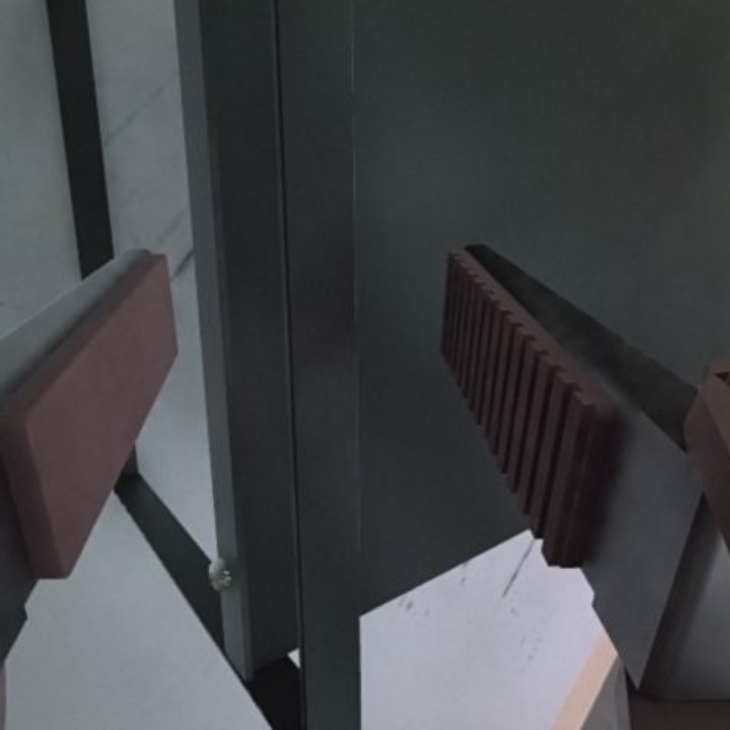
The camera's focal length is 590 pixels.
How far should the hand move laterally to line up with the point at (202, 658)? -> 6.1 centimetres left to line up with the point at (202, 658).
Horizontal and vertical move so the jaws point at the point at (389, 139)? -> Correction is 2.1 centimetres right and 2.4 centimetres up.
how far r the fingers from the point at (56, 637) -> Roughly 24.8 centimetres.
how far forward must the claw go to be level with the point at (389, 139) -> That'd be 5.5 centimetres.
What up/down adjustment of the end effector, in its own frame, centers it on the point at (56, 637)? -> The TCP, moving up or down in the gripper's own frame to center on the point at (56, 637), needs to go 19.7 centimetres down.
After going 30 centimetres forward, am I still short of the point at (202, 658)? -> No.
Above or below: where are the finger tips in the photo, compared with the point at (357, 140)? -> In the photo, the finger tips are below the point at (357, 140).
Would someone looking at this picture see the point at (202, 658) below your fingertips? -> Yes.
